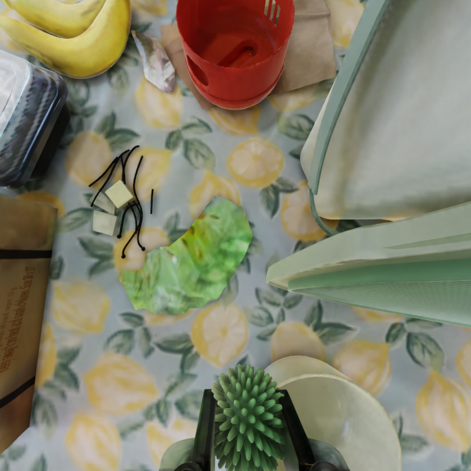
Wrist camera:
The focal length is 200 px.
How would you describe where the crinkled green sheet at [177, 286] is, relative to the fingers, on all three gripper axes?
=> 0.072 m to the left, 0.036 m up and 0.133 m forward, gripper frame.
Is the small square block at [104, 225] further left than the gripper is?
=> Yes
Can you tell me the distance from the gripper's fingers to the bananas at [91, 27]?
=> My estimate: 0.415 m.
To line the hand up with the thin black strands at [143, 249], how far left or right, and how far up or down?
=> You'd go 0.119 m to the left and 0.080 m up.
How much approach distance remains between the fingertips and the small square block at [104, 225]?
=> The small square block at [104, 225]: 0.149 m.
How far in the gripper's pointing direction does the thin black strands at [143, 249] lie beyond the fingertips?
=> Close to 0.146 m.
